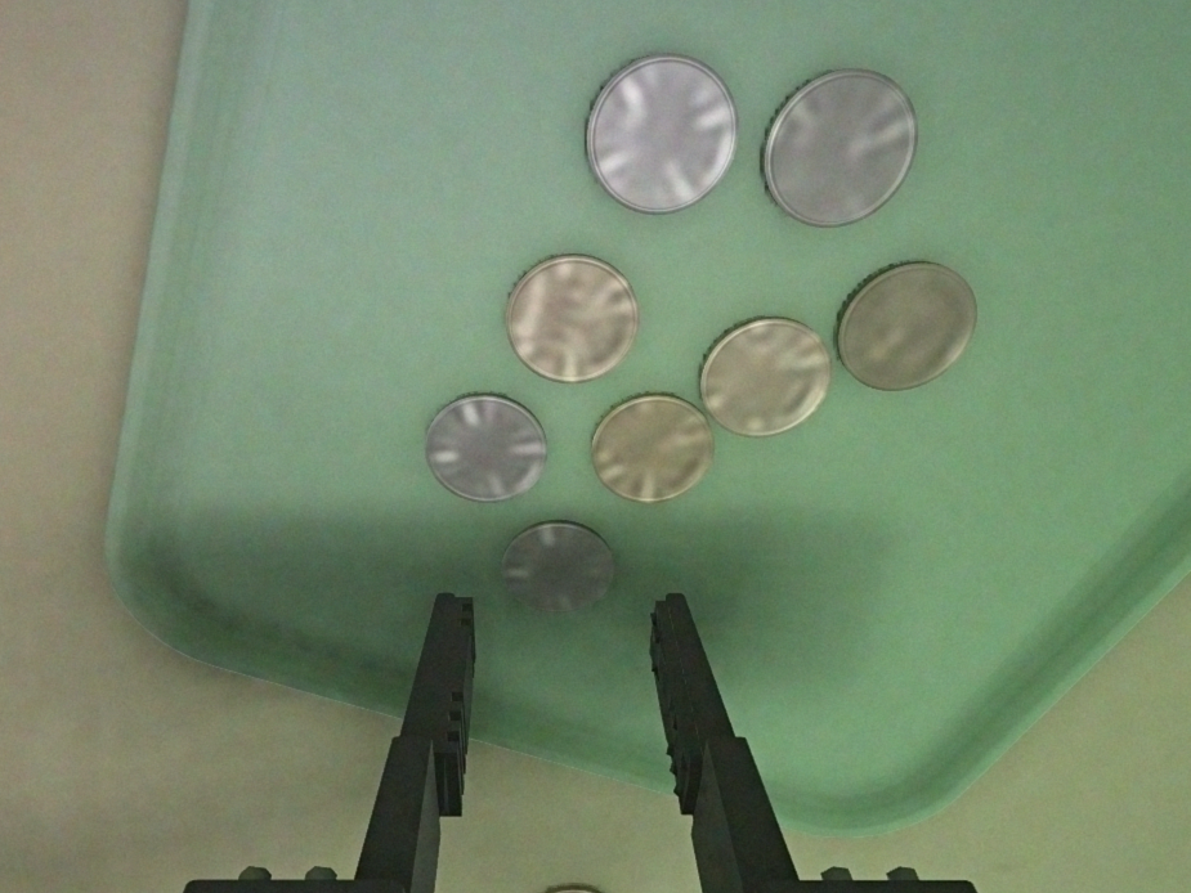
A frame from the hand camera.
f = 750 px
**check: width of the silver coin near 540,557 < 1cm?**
No

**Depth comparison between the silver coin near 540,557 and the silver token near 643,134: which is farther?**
The silver coin is more distant.

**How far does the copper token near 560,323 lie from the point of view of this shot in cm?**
13.3cm or so.

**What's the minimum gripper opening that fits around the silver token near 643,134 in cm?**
2.4cm or so.

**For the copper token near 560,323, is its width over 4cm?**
No

